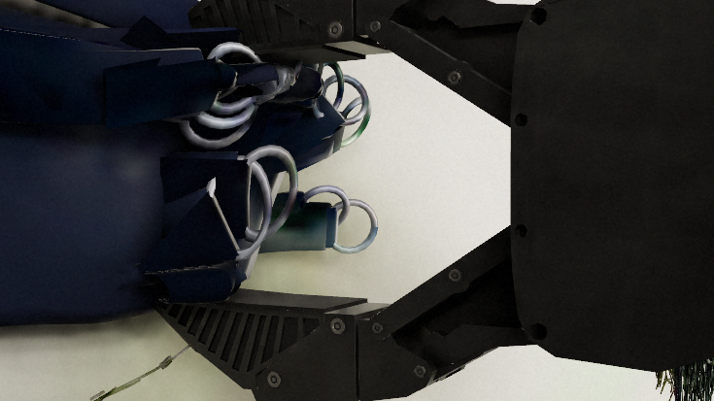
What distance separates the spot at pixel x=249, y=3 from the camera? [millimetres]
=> 241 mm
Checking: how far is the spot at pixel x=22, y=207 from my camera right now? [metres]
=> 0.221 m
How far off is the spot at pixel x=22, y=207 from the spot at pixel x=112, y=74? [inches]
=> 1.7 in
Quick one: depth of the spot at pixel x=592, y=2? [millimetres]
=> 177 mm
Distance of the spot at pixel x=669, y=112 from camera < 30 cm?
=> Yes
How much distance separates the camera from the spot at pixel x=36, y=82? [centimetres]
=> 20.9 cm
